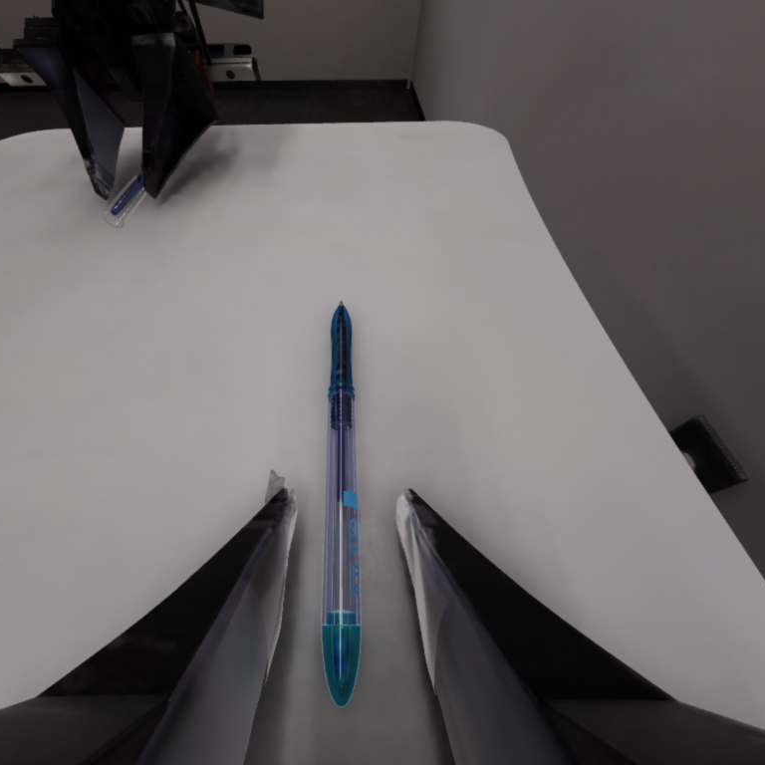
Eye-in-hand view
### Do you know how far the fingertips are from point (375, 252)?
14.7 cm.

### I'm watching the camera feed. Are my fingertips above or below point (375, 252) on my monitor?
Below.

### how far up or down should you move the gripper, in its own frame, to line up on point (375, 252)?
7.7 cm up.

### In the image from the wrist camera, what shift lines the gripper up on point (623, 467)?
9.4 cm to the right and 0.3 cm up.

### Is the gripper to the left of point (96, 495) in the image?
No.

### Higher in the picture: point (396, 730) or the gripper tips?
The gripper tips.

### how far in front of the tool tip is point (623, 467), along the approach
1.7 cm.

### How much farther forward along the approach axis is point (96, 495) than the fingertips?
1.2 cm.

